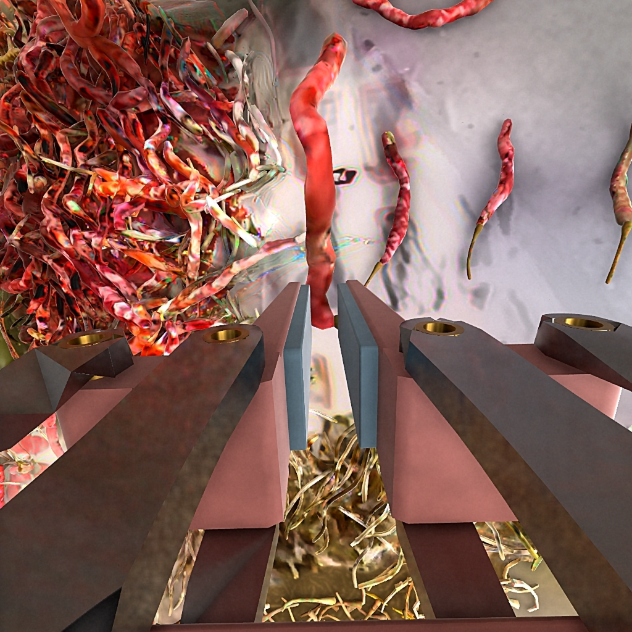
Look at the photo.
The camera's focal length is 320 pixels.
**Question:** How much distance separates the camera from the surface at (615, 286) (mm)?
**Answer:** 200

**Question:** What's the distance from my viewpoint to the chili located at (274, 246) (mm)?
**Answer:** 209

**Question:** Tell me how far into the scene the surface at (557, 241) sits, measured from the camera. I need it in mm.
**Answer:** 205

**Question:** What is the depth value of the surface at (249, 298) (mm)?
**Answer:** 230

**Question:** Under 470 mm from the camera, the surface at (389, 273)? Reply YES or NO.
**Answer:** YES

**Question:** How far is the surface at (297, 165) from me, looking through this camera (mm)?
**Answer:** 224

